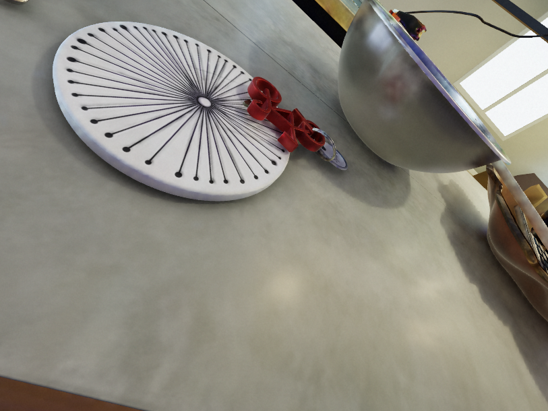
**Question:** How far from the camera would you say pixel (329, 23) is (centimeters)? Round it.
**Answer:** around 48 centimeters

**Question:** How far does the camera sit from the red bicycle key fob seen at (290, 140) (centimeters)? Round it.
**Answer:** around 12 centimeters

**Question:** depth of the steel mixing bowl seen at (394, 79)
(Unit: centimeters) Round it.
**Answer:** around 14 centimeters

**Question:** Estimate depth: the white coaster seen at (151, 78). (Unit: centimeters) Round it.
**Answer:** around 10 centimeters

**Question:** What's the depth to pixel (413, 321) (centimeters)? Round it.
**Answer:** around 13 centimeters

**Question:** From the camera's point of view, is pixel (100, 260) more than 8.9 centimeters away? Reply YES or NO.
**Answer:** NO

